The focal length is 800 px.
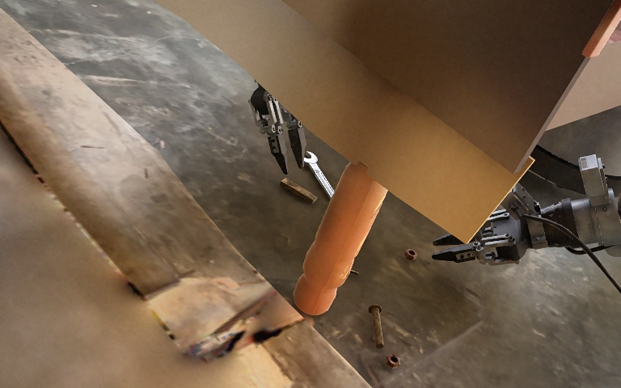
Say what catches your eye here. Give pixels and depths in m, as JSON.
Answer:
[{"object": "rusty bolt", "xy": [378, 342], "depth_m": 0.976}, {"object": "silver open end wrench", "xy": [326, 187], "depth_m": 1.219}, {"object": "brown wooden block", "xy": [297, 188], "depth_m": 1.185}]

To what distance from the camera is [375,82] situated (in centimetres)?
84.4

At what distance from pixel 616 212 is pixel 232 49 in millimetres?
535

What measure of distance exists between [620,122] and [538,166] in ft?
0.494

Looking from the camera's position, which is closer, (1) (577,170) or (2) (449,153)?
(2) (449,153)

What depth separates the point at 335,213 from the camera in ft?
2.974

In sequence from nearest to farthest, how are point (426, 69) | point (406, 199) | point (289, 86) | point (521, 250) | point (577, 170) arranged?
point (426, 69)
point (406, 199)
point (289, 86)
point (521, 250)
point (577, 170)

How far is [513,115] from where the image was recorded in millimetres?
734

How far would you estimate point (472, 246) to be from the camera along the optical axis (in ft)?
3.656

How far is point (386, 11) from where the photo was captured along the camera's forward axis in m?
0.800

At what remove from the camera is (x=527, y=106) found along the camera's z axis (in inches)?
28.46

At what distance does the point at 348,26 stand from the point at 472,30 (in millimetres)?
146

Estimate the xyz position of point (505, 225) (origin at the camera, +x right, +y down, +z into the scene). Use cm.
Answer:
(27.4, 4.4, 111.8)

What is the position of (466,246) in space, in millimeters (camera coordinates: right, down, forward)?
(218, 74, 1110)

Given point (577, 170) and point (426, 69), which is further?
point (577, 170)

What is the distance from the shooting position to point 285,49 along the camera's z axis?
3.008ft

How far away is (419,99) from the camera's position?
2.609ft

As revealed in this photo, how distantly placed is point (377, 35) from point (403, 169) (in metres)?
0.141
